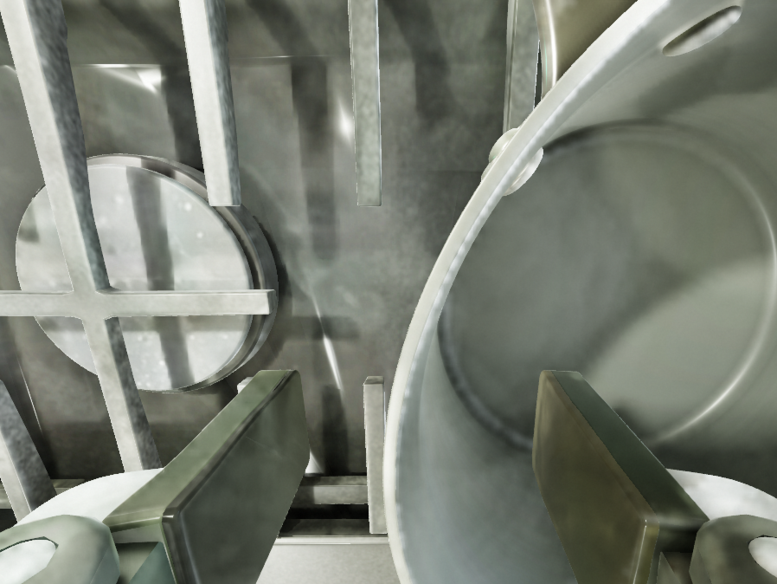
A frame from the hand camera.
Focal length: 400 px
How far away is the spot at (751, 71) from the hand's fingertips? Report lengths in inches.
4.7 in
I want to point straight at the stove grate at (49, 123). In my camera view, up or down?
up
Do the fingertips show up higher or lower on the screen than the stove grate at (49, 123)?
lower
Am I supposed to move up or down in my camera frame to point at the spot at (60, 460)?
down
